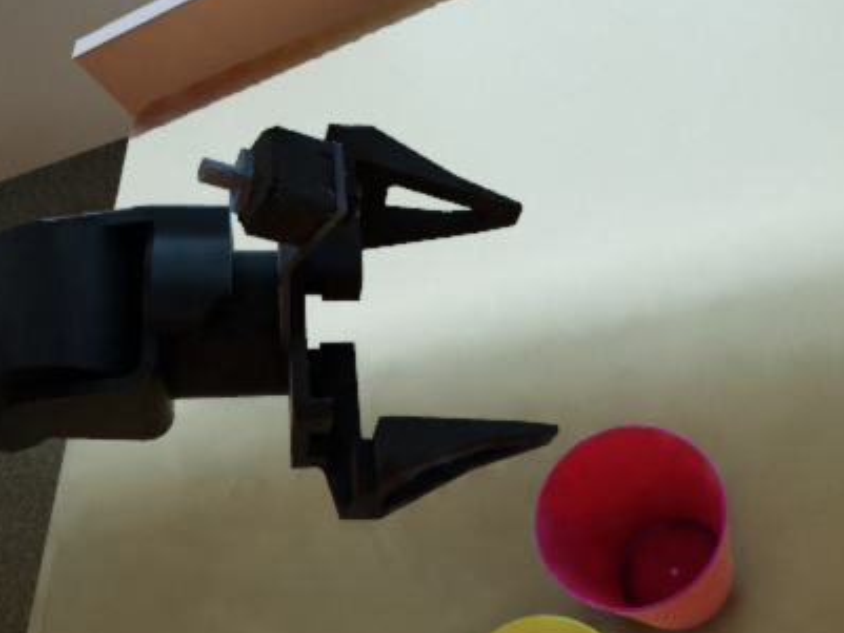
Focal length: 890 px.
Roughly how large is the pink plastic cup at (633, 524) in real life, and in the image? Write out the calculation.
Actual size ≈ 7.9 cm
Edges: (633, 424), (633, 617)
Size in pixels = 617 - 424 = 193 px
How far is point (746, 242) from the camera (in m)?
0.478
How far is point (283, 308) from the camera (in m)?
0.299
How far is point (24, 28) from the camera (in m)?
1.934
